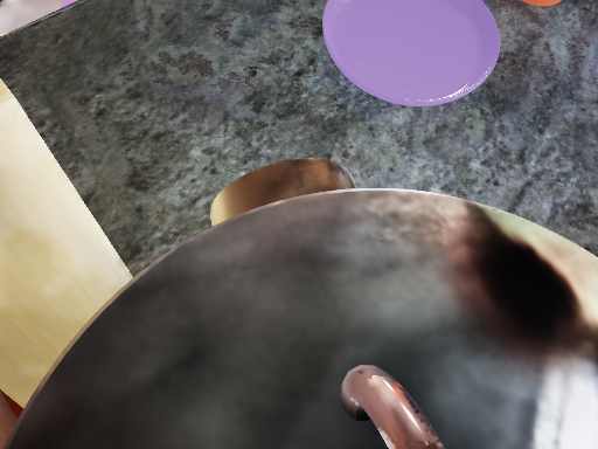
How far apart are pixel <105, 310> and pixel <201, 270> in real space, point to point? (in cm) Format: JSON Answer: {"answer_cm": 2.2}
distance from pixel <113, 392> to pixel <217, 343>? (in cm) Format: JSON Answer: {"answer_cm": 2.2}
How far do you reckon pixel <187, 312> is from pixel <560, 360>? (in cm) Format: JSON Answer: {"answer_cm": 7.9}
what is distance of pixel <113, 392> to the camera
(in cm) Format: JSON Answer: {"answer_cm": 10.9}
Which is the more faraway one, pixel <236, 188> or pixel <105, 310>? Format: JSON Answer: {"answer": "pixel <236, 188>"}
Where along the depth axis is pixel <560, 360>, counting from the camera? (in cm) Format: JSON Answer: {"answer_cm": 11.5}
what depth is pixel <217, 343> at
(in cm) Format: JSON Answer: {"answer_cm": 11.3}
